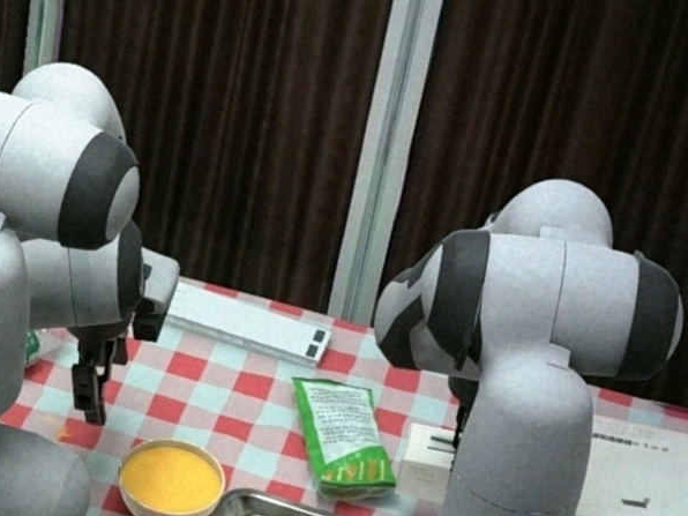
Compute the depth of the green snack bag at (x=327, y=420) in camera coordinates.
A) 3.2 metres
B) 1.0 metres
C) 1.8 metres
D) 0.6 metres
A)
